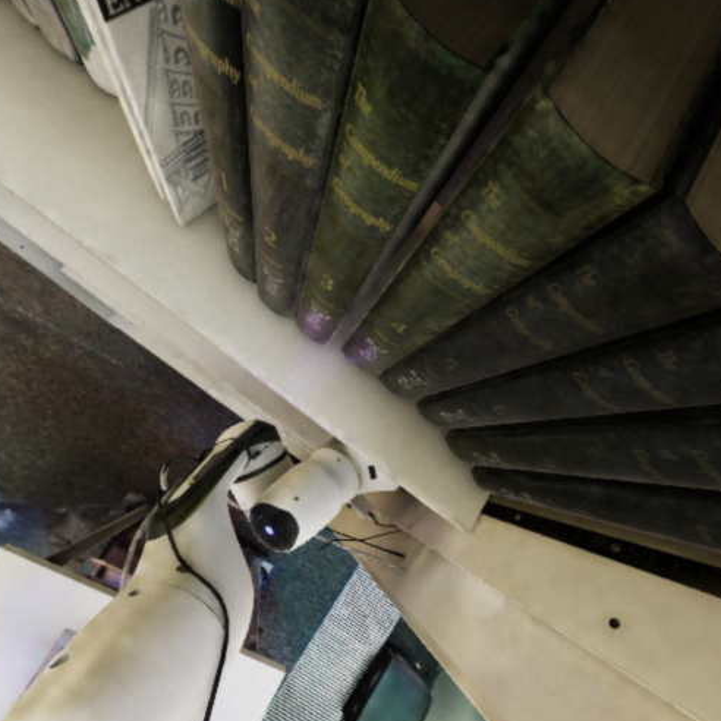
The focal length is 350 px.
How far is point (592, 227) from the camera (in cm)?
12.5
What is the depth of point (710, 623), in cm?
19.3
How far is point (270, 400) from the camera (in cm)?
73.2
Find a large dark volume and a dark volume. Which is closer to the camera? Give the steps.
Large dark volume: at (455, 15), depth ≈ 9.9 cm
Dark volume: at (667, 16), depth ≈ 12.2 cm
Compare the depths: 9.9 < 12.2
Answer: large dark volume
